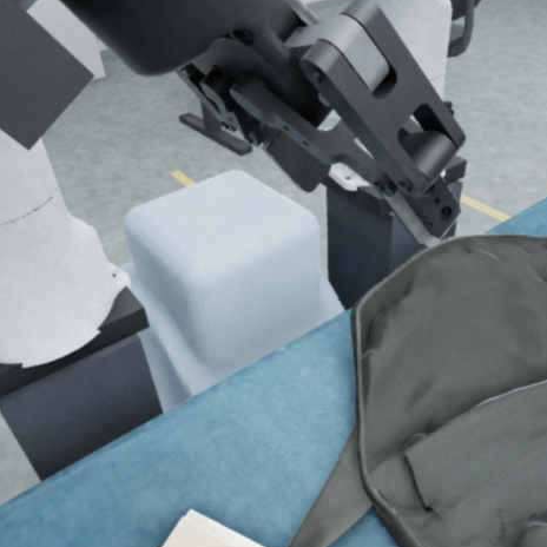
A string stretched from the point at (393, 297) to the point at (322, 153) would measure 319 mm.
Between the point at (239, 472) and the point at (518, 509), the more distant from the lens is the point at (239, 472).
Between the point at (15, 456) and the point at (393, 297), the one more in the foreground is the point at (393, 297).
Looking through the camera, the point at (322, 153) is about 192 mm away.
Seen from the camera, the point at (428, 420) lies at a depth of 435 mm.
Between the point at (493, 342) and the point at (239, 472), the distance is 238 mm.
